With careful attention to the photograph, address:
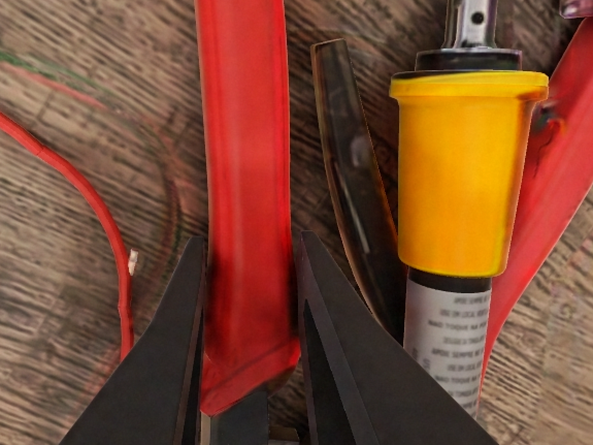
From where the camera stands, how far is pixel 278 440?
14.1cm

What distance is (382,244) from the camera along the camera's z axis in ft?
0.450

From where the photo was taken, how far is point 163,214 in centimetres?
13.4

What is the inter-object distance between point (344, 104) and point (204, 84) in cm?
3.3

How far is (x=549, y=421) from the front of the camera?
0.629 ft

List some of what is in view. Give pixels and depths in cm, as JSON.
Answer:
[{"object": "soldering iron", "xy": [446, 135], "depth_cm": 11.4}]

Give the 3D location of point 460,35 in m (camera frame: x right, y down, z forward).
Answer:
(0.034, -0.040, 0.117)

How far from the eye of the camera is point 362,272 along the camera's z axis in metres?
0.139

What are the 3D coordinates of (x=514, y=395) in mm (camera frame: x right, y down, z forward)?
(66, 53, 184)

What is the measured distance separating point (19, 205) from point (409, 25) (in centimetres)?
10.5

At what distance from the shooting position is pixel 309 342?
4.67 inches

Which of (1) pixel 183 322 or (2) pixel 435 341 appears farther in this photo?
(2) pixel 435 341

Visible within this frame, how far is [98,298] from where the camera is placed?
5.38 inches

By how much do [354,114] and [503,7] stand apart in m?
0.050

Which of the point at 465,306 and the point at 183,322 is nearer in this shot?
the point at 183,322

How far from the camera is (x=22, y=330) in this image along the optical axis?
134mm

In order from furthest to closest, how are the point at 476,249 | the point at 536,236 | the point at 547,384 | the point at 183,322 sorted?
the point at 547,384 > the point at 536,236 > the point at 476,249 > the point at 183,322

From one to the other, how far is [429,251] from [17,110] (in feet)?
0.320
